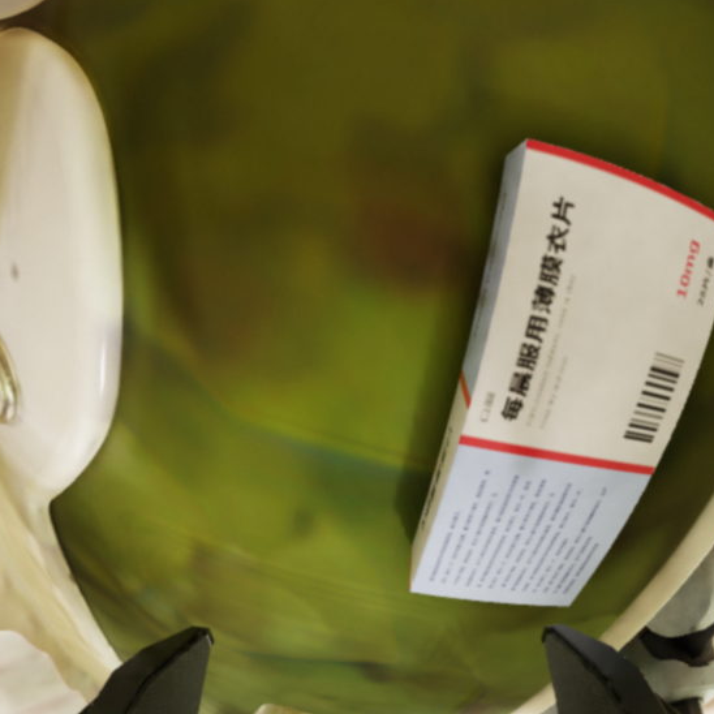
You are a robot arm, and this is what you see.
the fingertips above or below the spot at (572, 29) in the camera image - Below.
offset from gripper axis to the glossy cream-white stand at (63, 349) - Left by 0.118 m, up by 0.064 m.
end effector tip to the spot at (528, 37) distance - 0.163 m.
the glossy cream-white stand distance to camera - 0.116 m.
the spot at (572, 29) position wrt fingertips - Right by 0.057 m, up by 0.161 m, forward by 0.023 m.
